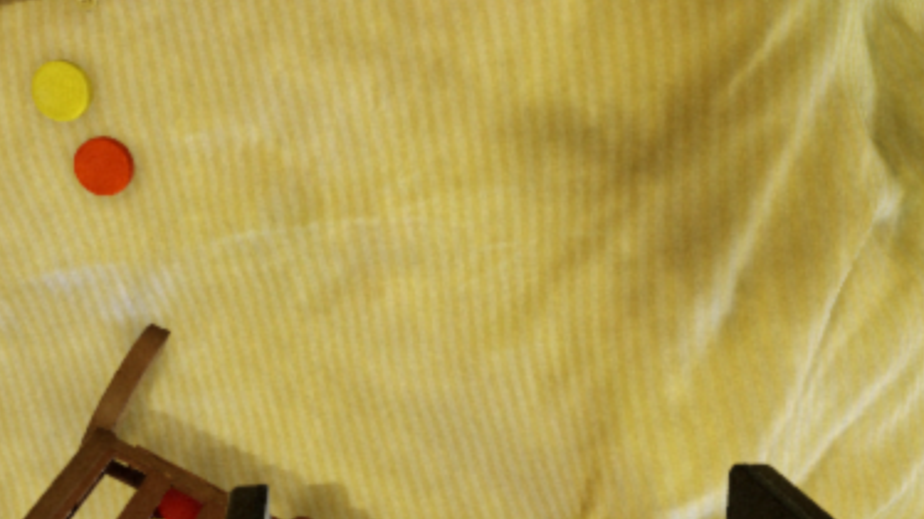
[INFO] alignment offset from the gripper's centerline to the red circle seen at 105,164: 14.2 centimetres left and 2.9 centimetres up.
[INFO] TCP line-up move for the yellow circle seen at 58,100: 16.4 centimetres left and 6.3 centimetres up.
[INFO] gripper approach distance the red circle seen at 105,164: 35.8 centimetres.
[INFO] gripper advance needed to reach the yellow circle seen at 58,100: 35.7 centimetres.
